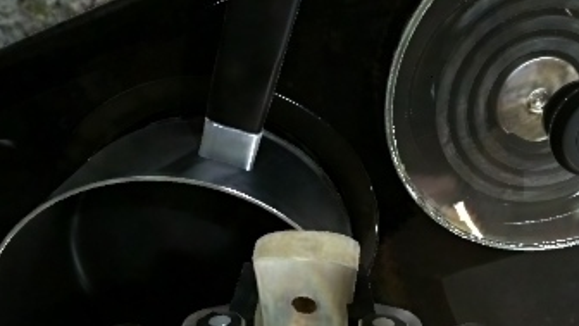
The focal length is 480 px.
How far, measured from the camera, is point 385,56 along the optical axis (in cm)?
29.8

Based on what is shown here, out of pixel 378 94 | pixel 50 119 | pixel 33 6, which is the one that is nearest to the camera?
pixel 378 94

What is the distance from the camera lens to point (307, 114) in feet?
1.031

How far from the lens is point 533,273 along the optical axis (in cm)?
36.2

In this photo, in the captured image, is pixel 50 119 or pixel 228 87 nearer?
pixel 228 87

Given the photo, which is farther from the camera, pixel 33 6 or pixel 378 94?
pixel 33 6

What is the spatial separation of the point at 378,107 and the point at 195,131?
119 millimetres

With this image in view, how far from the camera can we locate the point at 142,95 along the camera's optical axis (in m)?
0.314

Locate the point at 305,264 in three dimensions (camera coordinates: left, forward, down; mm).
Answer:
(-4, 116, 25)

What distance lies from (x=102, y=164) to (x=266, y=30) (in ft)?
0.377

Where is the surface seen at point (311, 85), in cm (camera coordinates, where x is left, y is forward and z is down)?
(-1.4, 30.9, -5.0)

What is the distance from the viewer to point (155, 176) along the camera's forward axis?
0.221 m

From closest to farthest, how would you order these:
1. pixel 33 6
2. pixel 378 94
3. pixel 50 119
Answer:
pixel 378 94, pixel 50 119, pixel 33 6

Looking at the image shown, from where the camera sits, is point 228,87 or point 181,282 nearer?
point 228,87

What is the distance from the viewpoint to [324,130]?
1.043ft

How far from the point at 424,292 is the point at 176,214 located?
202 mm

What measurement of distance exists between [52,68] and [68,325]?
0.172m

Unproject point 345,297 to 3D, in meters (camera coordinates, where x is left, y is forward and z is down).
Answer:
(-0.015, 0.122, 0.035)

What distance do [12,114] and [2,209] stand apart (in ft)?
0.255

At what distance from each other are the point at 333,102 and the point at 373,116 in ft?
0.092

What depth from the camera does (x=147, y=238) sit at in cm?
34.2

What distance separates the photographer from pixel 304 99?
31.3 cm

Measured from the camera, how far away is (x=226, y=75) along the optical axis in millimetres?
214
